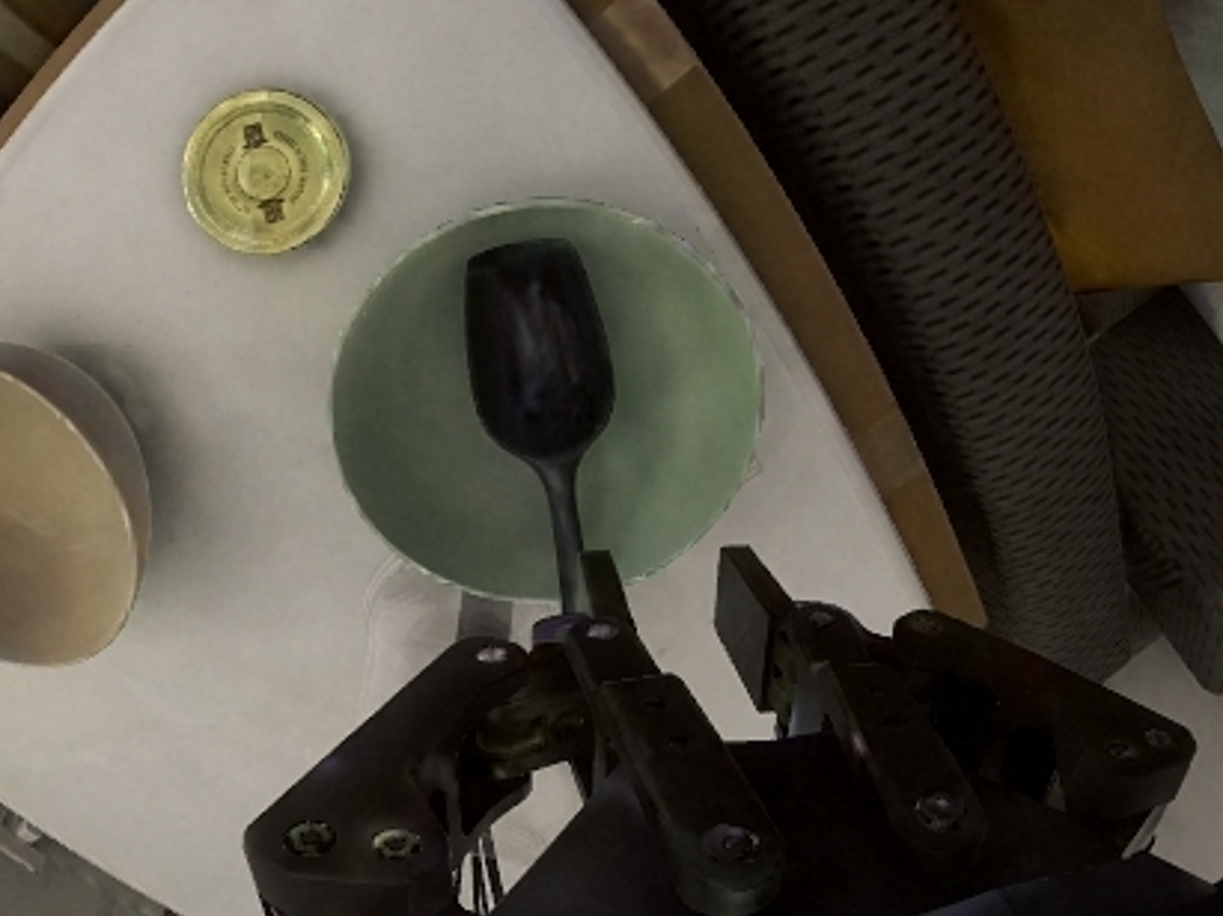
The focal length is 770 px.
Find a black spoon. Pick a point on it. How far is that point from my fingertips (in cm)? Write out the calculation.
Where the fingertips would meet: at (663, 588), depth ≈ 17.4 cm
Black spoon: at (557, 400), depth ≈ 29.6 cm
Forward = object depth - fingertip depth = 29.6 - 17.4 = 12.2 cm
Right of the fingertips ≈ -2.1 cm
Down from the fingertips ≈ -6.3 cm
Straight-line distance = √(forward² + right² + down²) = √(12.2² + (-2.1)² + (-6.3)²) = 13.9 cm
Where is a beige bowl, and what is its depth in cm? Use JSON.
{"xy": [28, 513], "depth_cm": 32.6}
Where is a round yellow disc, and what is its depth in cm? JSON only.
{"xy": [272, 182], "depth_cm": 25.8}
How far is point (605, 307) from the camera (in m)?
0.302
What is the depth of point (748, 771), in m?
0.093
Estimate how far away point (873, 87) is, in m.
0.308
